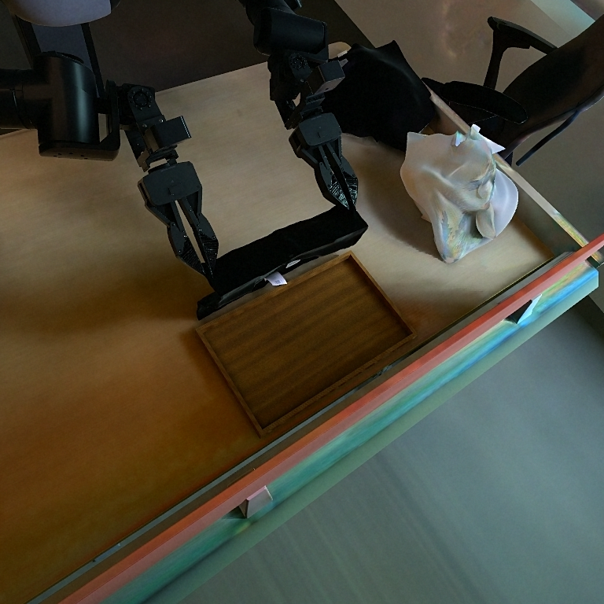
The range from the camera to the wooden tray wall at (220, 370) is 858 millimetres.
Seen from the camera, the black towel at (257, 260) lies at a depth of 771 millimetres.
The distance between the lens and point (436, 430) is 1677 millimetres.
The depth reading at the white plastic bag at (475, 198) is 1045 millimetres.
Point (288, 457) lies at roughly 462 millimetres from the camera.
